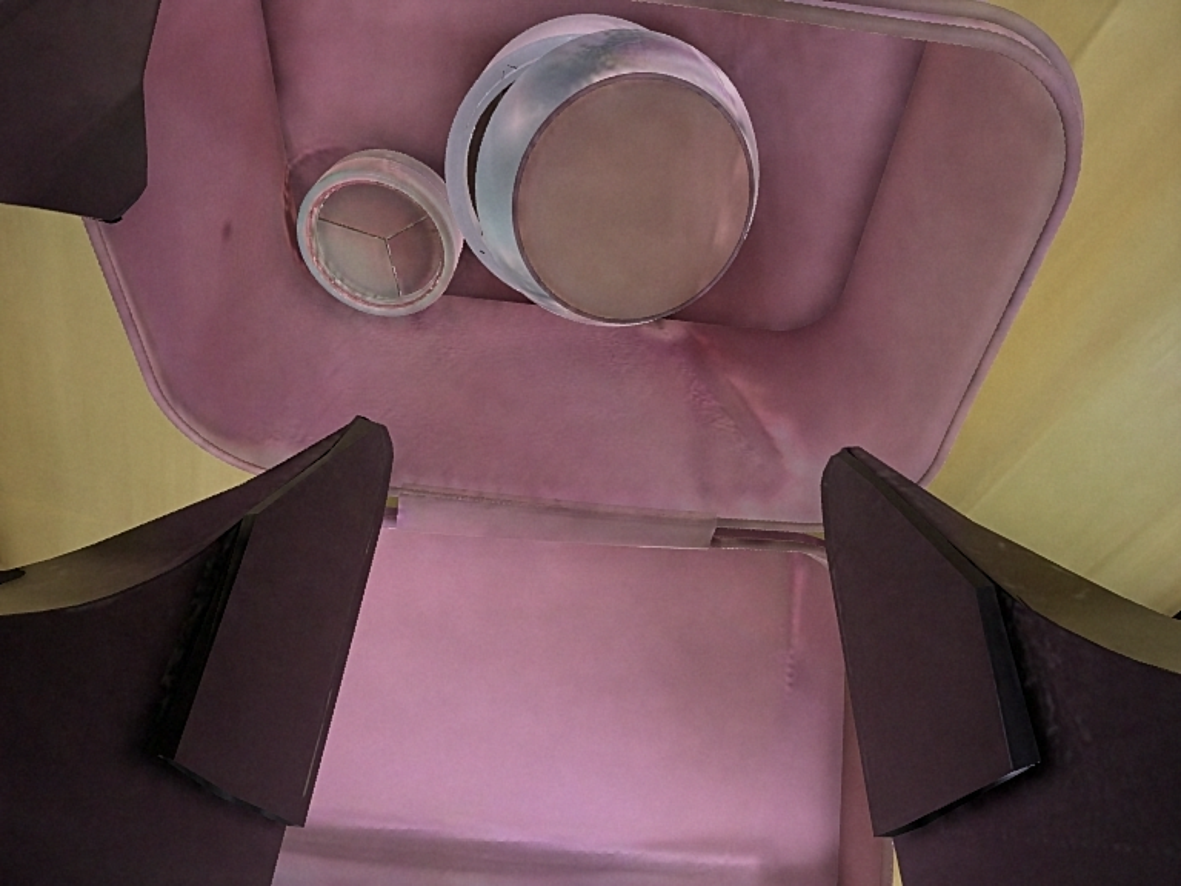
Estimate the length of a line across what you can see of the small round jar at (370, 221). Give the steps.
Actual size ≈ 4.7 cm
Opposite edges: (324, 175), (442, 293)
Size in pixels = √((442 - 324)² + (293 - 175)²) = 167 px
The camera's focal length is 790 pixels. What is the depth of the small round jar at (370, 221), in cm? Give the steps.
Distance from the camera = focal length · actual size / size in pixels = 790 · 4.7 / 167 = 22.2 cm
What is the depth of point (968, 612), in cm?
9.1
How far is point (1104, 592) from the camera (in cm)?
8.7
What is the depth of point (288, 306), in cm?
24.4
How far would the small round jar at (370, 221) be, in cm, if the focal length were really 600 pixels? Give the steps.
Distance from the camera = focal length · actual size / size in pixels = 600 · 4.7 / 167 = 16.9 cm
